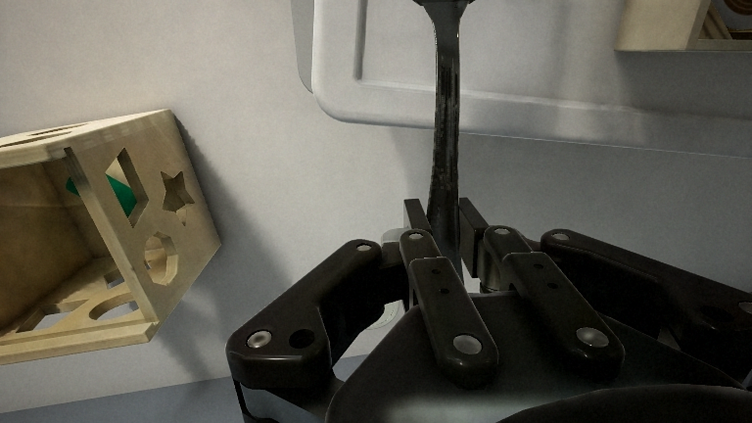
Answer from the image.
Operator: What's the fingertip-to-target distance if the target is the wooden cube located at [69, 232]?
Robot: 0.369 m
